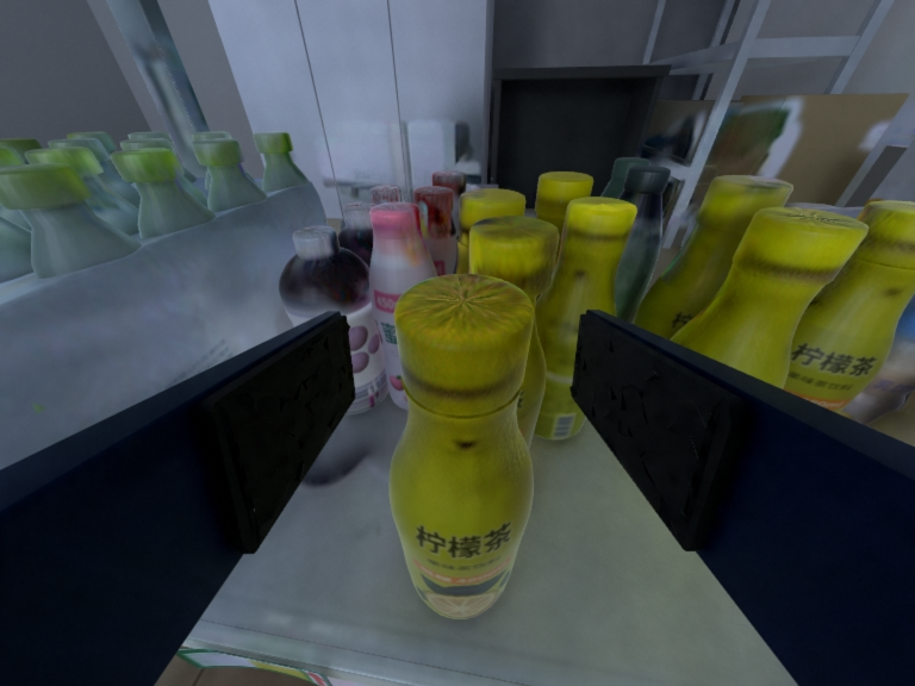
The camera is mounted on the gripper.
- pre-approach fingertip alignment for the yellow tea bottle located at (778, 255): right by 15.8cm; up by 2.5cm
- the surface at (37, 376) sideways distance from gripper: left by 17.7cm
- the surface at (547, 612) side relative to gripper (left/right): right
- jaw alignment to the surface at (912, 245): right by 25.4cm; up by 2.9cm
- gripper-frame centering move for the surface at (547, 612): right by 5.5cm; down by 19.1cm
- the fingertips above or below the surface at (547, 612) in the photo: above
